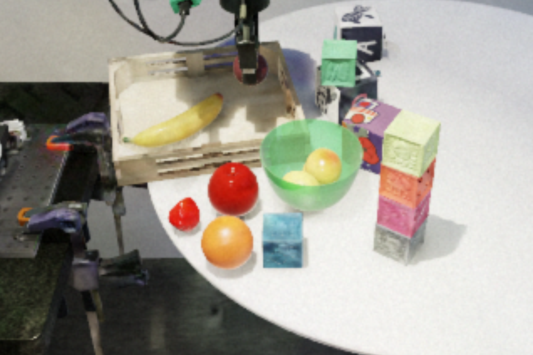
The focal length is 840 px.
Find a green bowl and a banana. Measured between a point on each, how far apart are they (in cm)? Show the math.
Green bowl: pixel (295, 139), depth ≈ 127.4 cm
Banana: pixel (153, 134), depth ≈ 131.6 cm
Gap in the image plane ≈ 22.5 cm
Depth gap = 131.6 − 127.4 = 4.2 cm
Distance = √(gap in the image plane² + depth gap²) = √(22.5² + 4.2²) = 22.9 cm
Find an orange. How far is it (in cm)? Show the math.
Pixel: (233, 241)
Opposite edges: (227, 216), (227, 269)
Size in the image = 269 − 216 = 53 px
True size ≈ 7.1 cm
Depth = focal length × true size ÷ size in the image = 840 × 7.1 ÷ 53 = 112.5 cm
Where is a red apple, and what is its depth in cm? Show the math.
Pixel: (237, 193)
Opposite edges: (208, 190), (259, 190)
Size in the image = 259 − 208 = 51 px
True size ≈ 7.3 cm
Depth = focal length × true size ÷ size in the image = 840 × 7.3 ÷ 51 = 120.2 cm
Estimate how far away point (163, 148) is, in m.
1.340
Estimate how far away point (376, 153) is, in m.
1.269
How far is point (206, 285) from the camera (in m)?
2.545
